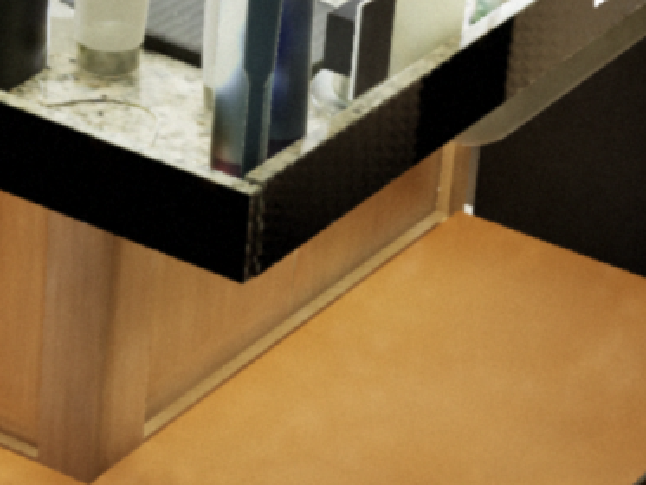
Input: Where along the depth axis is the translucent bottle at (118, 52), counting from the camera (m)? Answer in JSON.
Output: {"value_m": 3.82}
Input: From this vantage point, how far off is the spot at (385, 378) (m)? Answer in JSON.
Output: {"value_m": 4.86}
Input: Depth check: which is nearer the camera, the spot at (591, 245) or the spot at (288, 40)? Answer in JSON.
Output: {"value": "spot at (288, 40)"}
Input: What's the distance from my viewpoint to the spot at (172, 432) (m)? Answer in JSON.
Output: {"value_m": 4.69}
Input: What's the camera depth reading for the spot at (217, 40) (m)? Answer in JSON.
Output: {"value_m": 3.56}
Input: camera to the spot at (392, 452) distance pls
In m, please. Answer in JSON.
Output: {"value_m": 4.69}
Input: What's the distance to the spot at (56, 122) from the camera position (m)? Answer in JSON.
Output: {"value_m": 3.52}
